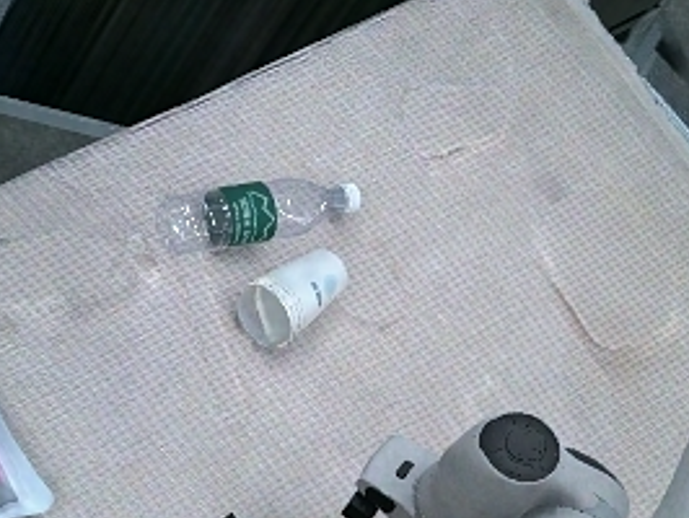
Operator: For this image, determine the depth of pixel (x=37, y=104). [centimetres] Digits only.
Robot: 364
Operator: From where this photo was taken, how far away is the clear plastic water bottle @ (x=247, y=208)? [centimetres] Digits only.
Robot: 279
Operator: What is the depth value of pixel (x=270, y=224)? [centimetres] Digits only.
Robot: 281
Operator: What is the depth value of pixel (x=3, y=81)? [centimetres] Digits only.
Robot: 359
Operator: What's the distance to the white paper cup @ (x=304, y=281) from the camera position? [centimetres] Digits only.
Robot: 277
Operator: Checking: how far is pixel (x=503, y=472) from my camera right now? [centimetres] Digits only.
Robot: 239
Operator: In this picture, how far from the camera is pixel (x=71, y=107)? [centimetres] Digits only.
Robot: 364
